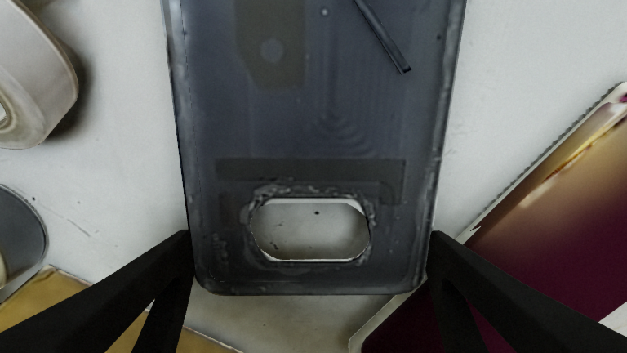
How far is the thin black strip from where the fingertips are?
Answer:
0.071 m.
